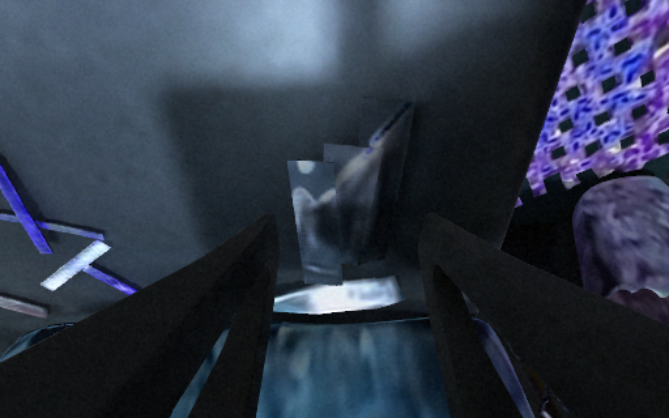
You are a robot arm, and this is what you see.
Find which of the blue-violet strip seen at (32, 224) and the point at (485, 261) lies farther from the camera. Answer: the blue-violet strip seen at (32, 224)
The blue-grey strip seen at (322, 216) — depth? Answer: 101mm
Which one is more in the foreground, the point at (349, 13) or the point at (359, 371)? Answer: the point at (349, 13)
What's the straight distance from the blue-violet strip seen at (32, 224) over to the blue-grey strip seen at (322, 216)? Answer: 95mm
